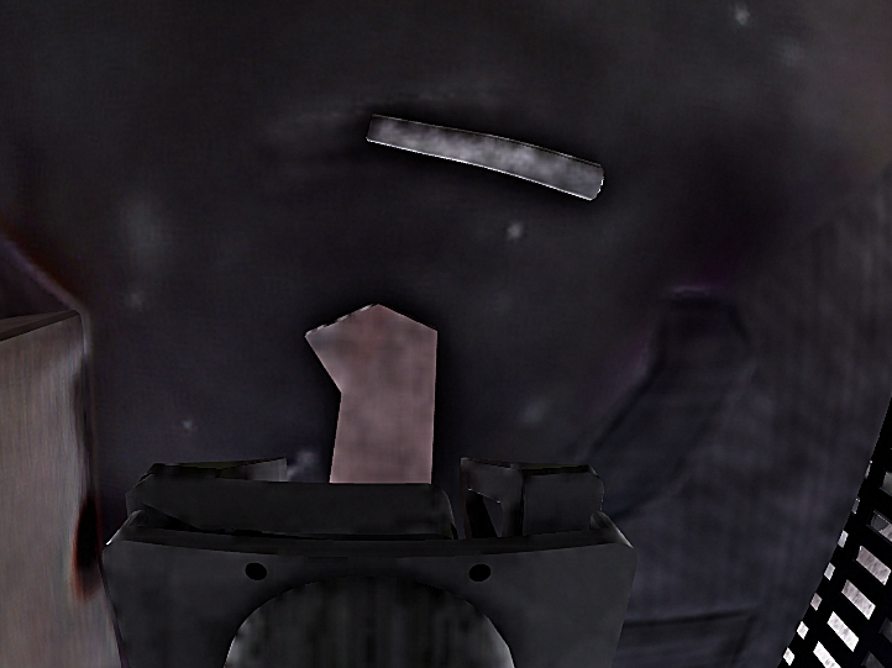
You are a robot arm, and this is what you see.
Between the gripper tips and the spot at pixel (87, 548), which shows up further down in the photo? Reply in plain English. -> In the photo, the spot at pixel (87, 548) appears further down.
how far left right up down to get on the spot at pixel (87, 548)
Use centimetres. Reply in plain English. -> The move is 12.4 cm left and 4.8 cm down.
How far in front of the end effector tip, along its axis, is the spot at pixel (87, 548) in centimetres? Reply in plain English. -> 0.7 cm more.
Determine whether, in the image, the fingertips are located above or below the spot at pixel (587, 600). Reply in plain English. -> The fingertips appear above the spot at pixel (587, 600) in the image.
